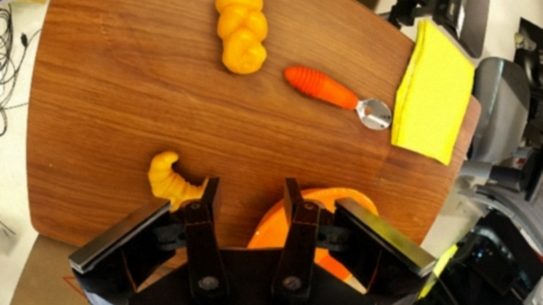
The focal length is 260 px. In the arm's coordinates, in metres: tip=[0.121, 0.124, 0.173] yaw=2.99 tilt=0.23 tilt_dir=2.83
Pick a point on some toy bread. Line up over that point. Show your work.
Toy bread: at (239, 1)
Spot straight below the gripper: (235, 153)
Error right in the picture: about 0.002 m
Error up in the picture: about 0.133 m
Picture right, in the arm's axes = (cos(yaw), sin(yaw)) = (cos(2.99), sin(2.99)) = (-0.989, 0.151)
Picture up, in the arm's axes = (-sin(yaw), cos(yaw)) = (-0.151, -0.989)
Move = error right * picture right + error up * picture up = 0.002 * (-0.989, 0.151) + 0.133 * (-0.151, -0.989) = (-0.022, -0.131) m
Target = tip + move = (0.121, 0.124) + (-0.022, -0.131) = (0.099, -0.007) m
Distance to move = sqrt((-0.022)^2 + (-0.131)^2) = 0.133 m
Lined up before the move (within 0.02 m)? 0.133 >= 0.02, so no
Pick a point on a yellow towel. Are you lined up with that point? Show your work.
Yellow towel: at (422, 115)
Spot straight below the gripper: (235, 153)
Error right in the picture: about 0.230 m
Error up in the picture: about 0.033 m
Picture right, in the arm's axes = (cos(yaw), sin(yaw)) = (cos(2.99), sin(2.99)) = (-0.989, 0.151)
Picture up, in the arm's axes = (-sin(yaw), cos(yaw)) = (-0.151, -0.989)
Move = error right * picture right + error up * picture up = 0.230 * (-0.989, 0.151) + 0.033 * (-0.151, -0.989) = (-0.232, 0.002) m
Target = tip + move = (0.121, 0.124) + (-0.232, 0.002) = (-0.111, 0.126) m
Distance to move = sqrt((-0.232)^2 + 0.002^2) = 0.232 m
Lined up (within 0.02 m)? 0.232 >= 0.02, so no
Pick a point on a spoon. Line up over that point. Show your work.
Spoon: at (298, 78)
Spot straight below the gripper: (235, 153)
Error right in the picture: about 0.055 m
Error up in the picture: about 0.069 m
Picture right, in the arm's axes = (cos(yaw), sin(yaw)) = (cos(2.99), sin(2.99)) = (-0.989, 0.151)
Picture up, in the arm's axes = (-sin(yaw), cos(yaw)) = (-0.151, -0.989)
Move = error right * picture right + error up * picture up = 0.055 * (-0.989, 0.151) + 0.069 * (-0.151, -0.989) = (-0.065, -0.060) m
Target = tip + move = (0.121, 0.124) + (-0.065, -0.060) = (0.056, 0.064) m
Distance to move = sqrt((-0.065)^2 + (-0.060)^2) = 0.088 m
Lined up before the move (within 0.02 m)? 0.088 >= 0.02, so no
